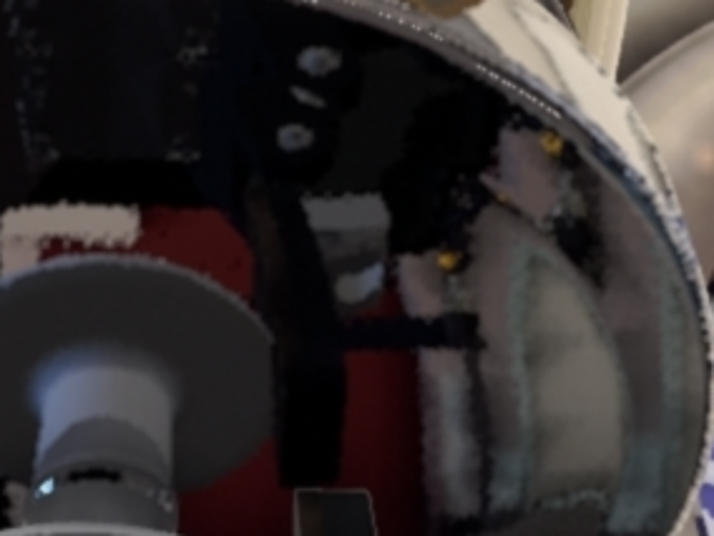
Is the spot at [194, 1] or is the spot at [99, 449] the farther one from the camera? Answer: the spot at [99, 449]
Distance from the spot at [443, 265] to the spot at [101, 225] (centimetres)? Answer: 3.1 centimeters
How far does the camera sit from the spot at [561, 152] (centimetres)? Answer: 13.0 centimeters
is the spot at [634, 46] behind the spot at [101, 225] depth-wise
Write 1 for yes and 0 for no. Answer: 1
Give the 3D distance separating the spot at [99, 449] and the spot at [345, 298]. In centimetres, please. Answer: 3.0 centimeters
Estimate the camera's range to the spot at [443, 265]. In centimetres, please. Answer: 13.6 centimeters
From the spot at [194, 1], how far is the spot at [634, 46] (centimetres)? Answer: 26.3 centimeters
